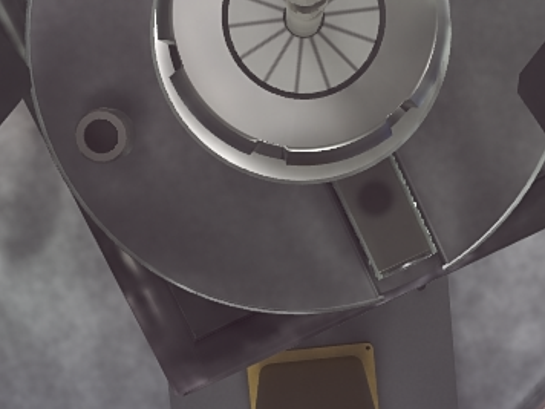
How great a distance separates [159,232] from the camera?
21.0 centimetres

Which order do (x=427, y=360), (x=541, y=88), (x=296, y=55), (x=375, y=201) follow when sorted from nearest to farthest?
(x=541, y=88) < (x=296, y=55) < (x=375, y=201) < (x=427, y=360)

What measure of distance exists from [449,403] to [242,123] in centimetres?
126.4

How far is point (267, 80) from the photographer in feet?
0.472

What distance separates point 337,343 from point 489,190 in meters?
1.140

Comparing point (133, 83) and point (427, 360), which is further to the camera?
point (427, 360)

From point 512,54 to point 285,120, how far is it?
3.29 inches

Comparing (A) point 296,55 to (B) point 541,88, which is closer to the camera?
(B) point 541,88

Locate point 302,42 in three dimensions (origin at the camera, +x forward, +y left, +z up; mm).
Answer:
(143, -5, 27)

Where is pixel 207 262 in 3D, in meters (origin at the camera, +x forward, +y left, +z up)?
(0.210, 0.016, -0.014)

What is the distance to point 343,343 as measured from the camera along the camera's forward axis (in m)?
1.321

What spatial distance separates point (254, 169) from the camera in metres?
0.182

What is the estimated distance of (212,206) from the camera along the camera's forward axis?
0.684 feet

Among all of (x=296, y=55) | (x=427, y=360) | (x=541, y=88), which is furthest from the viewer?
(x=427, y=360)

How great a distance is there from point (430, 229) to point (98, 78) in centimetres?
8.7

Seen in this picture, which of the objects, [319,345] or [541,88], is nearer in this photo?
[541,88]

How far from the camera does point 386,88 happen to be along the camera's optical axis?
14.3cm

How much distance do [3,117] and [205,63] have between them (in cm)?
4.1

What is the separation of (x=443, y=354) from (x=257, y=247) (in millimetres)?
1167

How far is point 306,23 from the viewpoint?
12.3 cm

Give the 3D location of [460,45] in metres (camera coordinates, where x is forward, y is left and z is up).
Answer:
(0.203, -0.045, 0.038)

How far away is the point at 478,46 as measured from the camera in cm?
20.3

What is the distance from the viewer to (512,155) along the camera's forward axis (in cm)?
20.6
